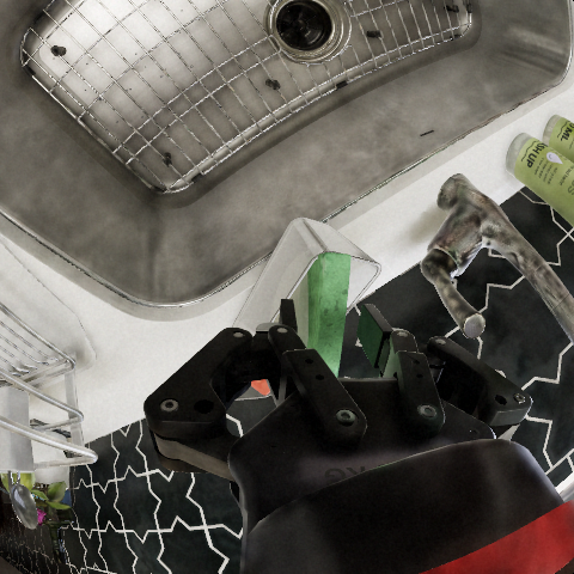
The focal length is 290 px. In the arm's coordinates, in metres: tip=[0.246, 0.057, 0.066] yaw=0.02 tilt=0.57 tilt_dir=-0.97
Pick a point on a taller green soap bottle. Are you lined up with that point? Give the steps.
Taller green soap bottle: pixel (545, 163)
Spot straight below the gripper: (316, 297)
Error right in the picture ≈ 0.295 m
Error up in the picture ≈ 0.103 m
Picture right, in the arm's axes = (cos(yaw), sin(yaw)) = (cos(0.02), sin(0.02)) = (1.000, 0.020)
Picture up, in the arm's axes = (-sin(yaw), cos(yaw)) = (-0.020, 1.000)
Move = error right × picture right + error up × picture up = 0.295 × (1.000, 0.020) + 0.103 × (-0.020, 1.000) = (0.293, 0.109) m
Goal = tip + move = (0.246, 0.057) + (0.293, 0.109) = (0.539, 0.166) m
Length of the move = √(0.293² + 0.109²) = 0.313 m
Lined up (within 0.02 m)? 0.313 ≥ 0.02, so no
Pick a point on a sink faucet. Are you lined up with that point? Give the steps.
Sink faucet: pixel (465, 239)
Spot straight below the gripper: (316, 297)
Error right in the picture ≈ 0.160 m
Error up in the picture ≈ 0.014 m
Picture right, in the arm's axes = (cos(yaw), sin(yaw)) = (cos(0.02), sin(0.02)) = (1.000, 0.020)
Picture up, in the arm's axes = (-sin(yaw), cos(yaw)) = (-0.020, 1.000)
Move = error right × picture right + error up × picture up = 0.160 × (1.000, 0.020) + 0.014 × (-0.020, 1.000) = (0.160, 0.017) m
Goal = tip + move = (0.246, 0.057) + (0.160, 0.017) = (0.406, 0.074) m
Length of the move = √(0.160² + 0.017²) = 0.161 m
Lined up (within 0.02 m)? 0.161 ≥ 0.02, so no
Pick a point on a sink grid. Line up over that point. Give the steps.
Sink grid: pixel (60, 49)
Spot straight below the gripper: (316, 297)
Error right in the picture ≈ -0.218 m
Error up in the picture ≈ 0.175 m
Picture right, in the arm's axes = (cos(yaw), sin(yaw)) = (cos(0.02), sin(0.02)) = (1.000, 0.020)
Picture up, in the arm's axes = (-sin(yaw), cos(yaw)) = (-0.020, 1.000)
Move = error right × picture right + error up × picture up = -0.218 × (1.000, 0.020) + 0.175 × (-0.020, 1.000) = (-0.222, 0.171) m
Goal = tip + move = (0.246, 0.057) + (-0.222, 0.171) = (0.024, 0.228) m
Length of the move = √((-0.222)² + 0.171²) = 0.280 m
Lined up to begin with (within 0.02 m)? 0.280 ≥ 0.02, so no
